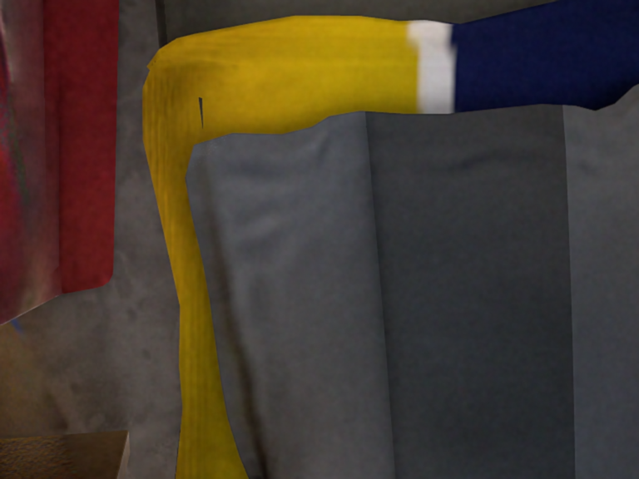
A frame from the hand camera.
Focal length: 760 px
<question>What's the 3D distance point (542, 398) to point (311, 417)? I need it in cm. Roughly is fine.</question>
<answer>Looks like 4 cm.</answer>
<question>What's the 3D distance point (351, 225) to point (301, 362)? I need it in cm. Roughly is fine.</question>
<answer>Looks like 3 cm.</answer>
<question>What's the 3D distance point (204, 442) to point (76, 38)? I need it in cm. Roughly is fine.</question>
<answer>Looks like 78 cm.</answer>
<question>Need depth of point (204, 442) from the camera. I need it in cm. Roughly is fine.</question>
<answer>Roughly 16 cm from the viewpoint.</answer>
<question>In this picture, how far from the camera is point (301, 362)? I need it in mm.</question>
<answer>Looks like 145 mm.</answer>
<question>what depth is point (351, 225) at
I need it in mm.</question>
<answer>That's 149 mm.</answer>
